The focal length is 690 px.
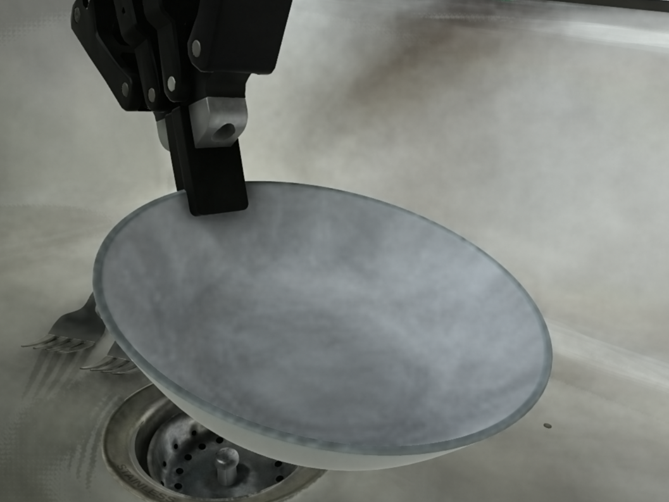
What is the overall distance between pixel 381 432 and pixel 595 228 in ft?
0.776

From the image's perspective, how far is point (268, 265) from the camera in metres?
0.256

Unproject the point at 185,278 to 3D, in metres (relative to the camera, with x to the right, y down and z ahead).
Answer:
(-0.050, 0.009, 0.233)

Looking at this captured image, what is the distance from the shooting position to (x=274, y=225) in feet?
0.854

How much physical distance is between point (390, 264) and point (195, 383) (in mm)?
93

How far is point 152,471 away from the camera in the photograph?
1.091 ft

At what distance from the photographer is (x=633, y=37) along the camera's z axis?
0.360m

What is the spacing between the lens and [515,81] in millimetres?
404

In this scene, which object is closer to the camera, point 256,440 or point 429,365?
point 256,440

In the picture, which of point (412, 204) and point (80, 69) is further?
point (80, 69)

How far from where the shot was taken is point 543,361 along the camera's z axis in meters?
0.197

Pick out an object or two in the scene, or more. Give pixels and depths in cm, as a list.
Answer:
- white bowl (459, 344): 23.4 cm
- large fork (116, 352): 38.5 cm
- small fork (83, 322): 40.3 cm

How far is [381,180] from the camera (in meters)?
0.476

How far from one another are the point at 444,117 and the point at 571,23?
0.093 m

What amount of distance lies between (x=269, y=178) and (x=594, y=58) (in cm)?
26.0

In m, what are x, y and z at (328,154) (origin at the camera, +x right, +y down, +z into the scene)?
(-0.004, -0.070, 0.503)

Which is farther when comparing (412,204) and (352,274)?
(412,204)

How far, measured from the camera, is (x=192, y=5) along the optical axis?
23.1cm
